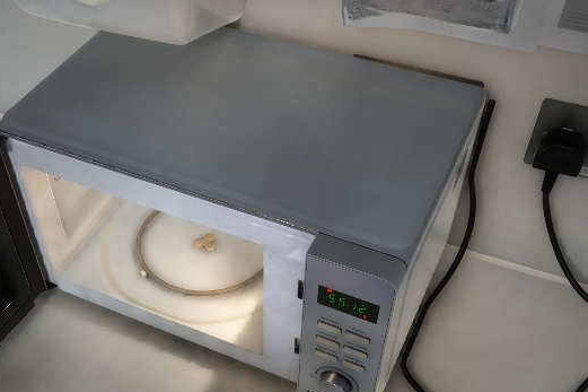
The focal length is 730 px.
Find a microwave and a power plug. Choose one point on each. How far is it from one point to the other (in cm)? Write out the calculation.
Microwave: at (81, 146), depth ≈ 70.7 cm
Power plug: at (555, 150), depth ≈ 75.7 cm
Gap across the image ≈ 48.5 cm
Depth gap = 75.7 - 70.7 = 5.0 cm
Total distance = √(gap across the image² + depth gap²) = √(48.5² + 5.0²) = 48.8 cm
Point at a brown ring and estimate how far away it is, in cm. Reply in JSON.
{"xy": [246, 282], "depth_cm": 86.3}
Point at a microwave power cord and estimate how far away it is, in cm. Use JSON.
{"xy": [471, 221], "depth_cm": 87.1}
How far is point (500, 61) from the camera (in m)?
0.743
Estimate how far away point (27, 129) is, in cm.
72.8
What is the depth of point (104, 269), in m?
0.890
